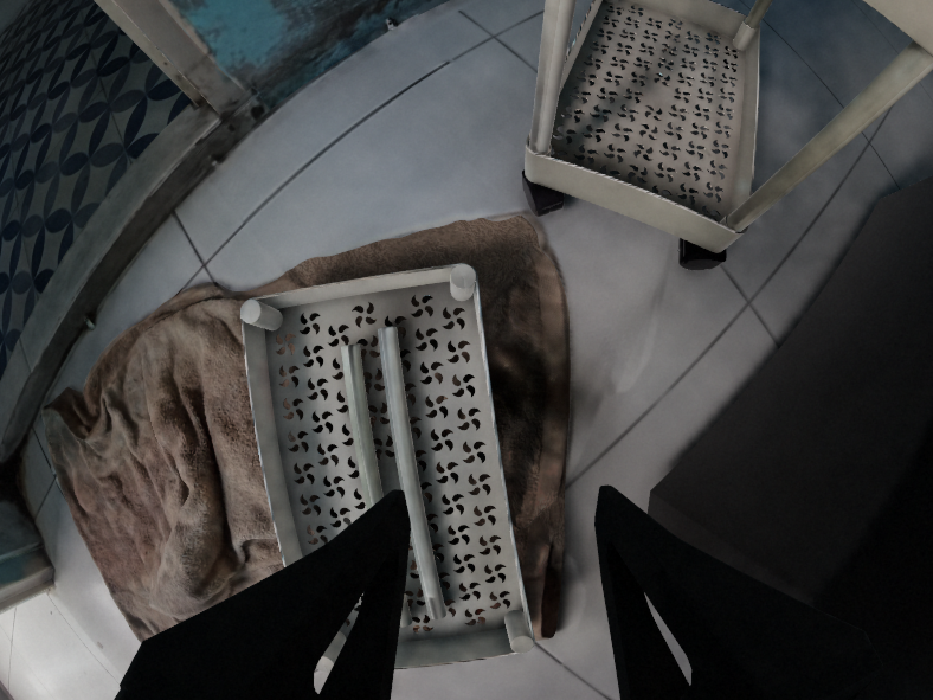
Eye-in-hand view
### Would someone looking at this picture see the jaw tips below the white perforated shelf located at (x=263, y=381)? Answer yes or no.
yes

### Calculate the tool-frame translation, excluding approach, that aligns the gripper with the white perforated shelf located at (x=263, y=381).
left by 19.4 cm, then down by 6.9 cm

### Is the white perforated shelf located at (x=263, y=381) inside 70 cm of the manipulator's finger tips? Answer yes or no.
yes

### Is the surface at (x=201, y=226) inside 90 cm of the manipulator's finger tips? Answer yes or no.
yes

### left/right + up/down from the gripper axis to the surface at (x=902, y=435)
right by 21.5 cm, then down by 2.4 cm

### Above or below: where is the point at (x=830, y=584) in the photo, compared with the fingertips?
below

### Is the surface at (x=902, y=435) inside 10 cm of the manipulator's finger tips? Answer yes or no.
no

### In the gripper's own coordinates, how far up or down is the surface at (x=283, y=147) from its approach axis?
up by 12.6 cm

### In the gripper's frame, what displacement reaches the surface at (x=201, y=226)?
left by 31.5 cm, then up by 5.5 cm, then forward by 30.4 cm

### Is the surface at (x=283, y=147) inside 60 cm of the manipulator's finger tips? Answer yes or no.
yes

